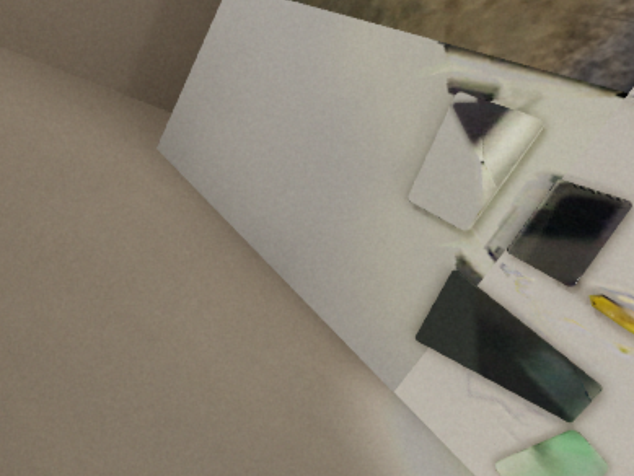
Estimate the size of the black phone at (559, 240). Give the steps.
Physical span ≈ 14.2 cm
Endpoints: (538, 270), (596, 190)
Apparent span = √((596 − 538)² + (270 − 190)²) = 99 px
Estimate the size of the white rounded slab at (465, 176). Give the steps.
Physical span ≈ 21.6 cm
Endpoints: (444, 219), (501, 106)
Apparent span = √((501 − 444)² + (219 − 106)²) = 127 px
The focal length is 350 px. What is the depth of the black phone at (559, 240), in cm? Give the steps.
Depth = focal length × physical span / apparent span = 350 × 14.2 / 99 = 50.2 cm
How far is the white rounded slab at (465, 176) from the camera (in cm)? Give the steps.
Depth = focal length × physical span / apparent span = 350 × 21.6 / 127 = 59.5 cm
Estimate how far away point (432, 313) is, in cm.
64.0
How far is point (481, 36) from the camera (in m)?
1.494
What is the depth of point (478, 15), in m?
1.513
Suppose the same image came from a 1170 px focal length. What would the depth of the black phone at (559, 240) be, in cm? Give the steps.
Depth = focal length × physical span / apparent span = 1170 × 14.2 / 99 = 167.8 cm
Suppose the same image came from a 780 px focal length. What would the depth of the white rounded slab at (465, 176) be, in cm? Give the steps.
Depth = focal length × physical span / apparent span = 780 × 21.6 / 127 = 132.7 cm
